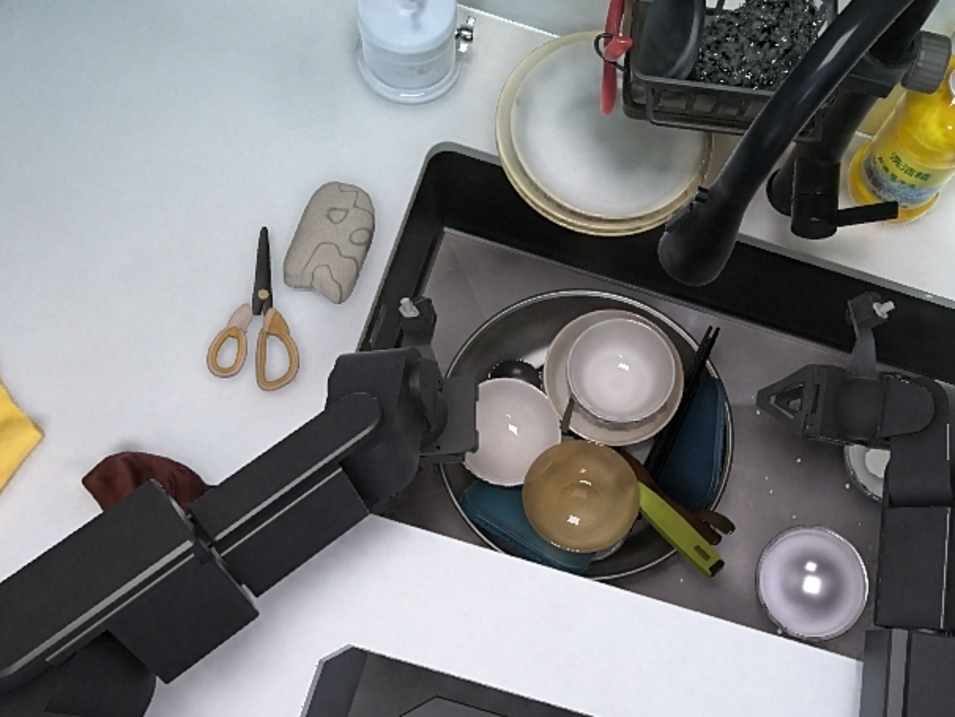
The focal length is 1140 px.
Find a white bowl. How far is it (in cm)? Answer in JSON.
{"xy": [626, 385], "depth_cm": 123.6}
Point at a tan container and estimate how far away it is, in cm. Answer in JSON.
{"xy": [577, 497], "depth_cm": 117.8}
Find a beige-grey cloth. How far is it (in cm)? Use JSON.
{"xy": [334, 263], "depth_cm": 104.0}
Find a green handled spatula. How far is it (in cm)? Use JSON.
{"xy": [661, 516], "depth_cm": 115.6}
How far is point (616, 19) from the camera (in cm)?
87.9
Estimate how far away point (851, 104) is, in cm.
94.6
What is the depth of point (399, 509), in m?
1.199
